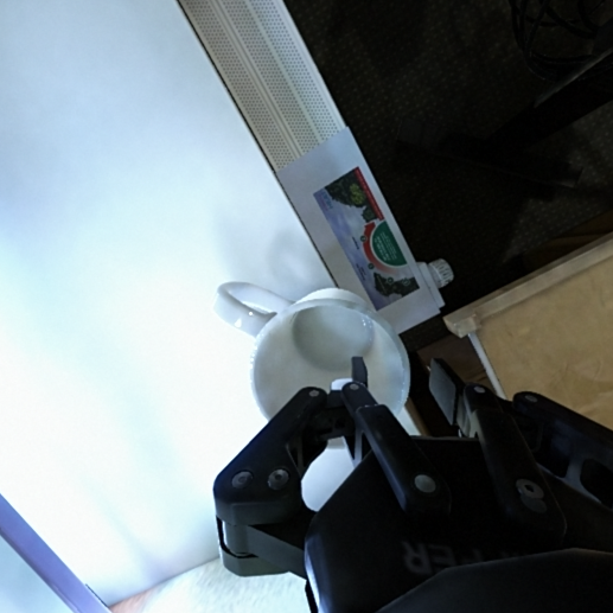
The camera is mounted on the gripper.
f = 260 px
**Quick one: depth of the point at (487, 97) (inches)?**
~31.4 in.

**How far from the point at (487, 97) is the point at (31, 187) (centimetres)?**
~118.4 cm.

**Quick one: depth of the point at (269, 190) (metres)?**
~0.225 m.

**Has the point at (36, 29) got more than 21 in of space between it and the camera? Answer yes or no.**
No.

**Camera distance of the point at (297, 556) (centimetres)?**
~6.3 cm.

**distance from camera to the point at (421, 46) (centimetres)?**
~80.2 cm.

